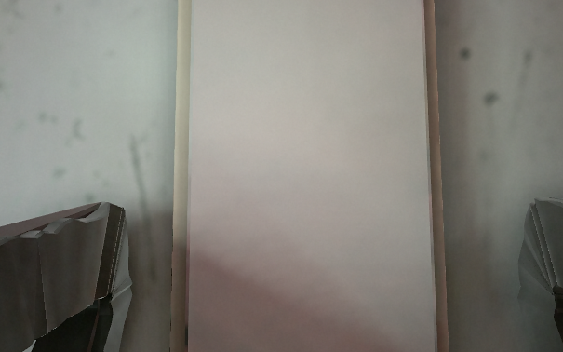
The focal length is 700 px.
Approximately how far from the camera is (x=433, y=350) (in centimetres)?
7.4

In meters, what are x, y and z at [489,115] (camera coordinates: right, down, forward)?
(0.031, -0.009, 0.103)

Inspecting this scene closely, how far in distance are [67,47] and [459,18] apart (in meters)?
0.059

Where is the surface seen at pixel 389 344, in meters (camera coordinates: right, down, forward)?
(0.012, 0.018, 0.074)

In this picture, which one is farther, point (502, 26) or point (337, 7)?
point (502, 26)

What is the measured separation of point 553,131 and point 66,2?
0.075 meters

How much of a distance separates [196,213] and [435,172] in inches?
1.12

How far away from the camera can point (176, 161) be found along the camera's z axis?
8.3cm

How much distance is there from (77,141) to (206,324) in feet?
0.135

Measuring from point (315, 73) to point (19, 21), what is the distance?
52 mm

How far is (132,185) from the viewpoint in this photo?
10.1cm

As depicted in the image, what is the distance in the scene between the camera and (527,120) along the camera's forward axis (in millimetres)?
103

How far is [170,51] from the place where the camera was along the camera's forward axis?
105 millimetres

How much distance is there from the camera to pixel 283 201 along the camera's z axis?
3.03 inches

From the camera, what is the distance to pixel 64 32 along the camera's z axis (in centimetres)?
10.5

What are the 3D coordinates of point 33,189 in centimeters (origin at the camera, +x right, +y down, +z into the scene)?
(-3.6, 0.2, 10.1)

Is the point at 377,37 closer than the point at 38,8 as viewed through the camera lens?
Yes

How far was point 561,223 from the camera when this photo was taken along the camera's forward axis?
0.266ft

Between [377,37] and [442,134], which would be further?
[442,134]

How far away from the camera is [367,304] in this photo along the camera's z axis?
7.5 centimetres
